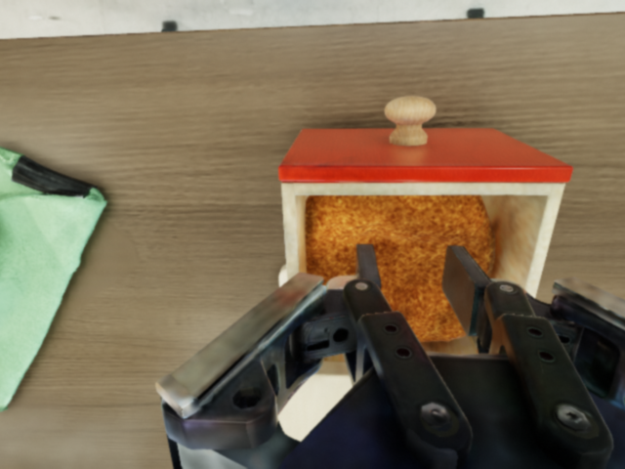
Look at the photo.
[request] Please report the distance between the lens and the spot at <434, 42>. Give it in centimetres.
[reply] Looks like 21.1 centimetres.
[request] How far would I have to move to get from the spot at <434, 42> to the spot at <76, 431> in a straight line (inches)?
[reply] Just about 17.8 inches.
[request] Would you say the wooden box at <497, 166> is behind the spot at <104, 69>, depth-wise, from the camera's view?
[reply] no
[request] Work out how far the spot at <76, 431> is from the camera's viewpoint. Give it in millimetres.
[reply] Around 376 millimetres.
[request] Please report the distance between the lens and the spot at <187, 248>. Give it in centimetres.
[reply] Estimated at 28.1 centimetres.
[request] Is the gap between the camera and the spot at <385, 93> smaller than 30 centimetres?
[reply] yes
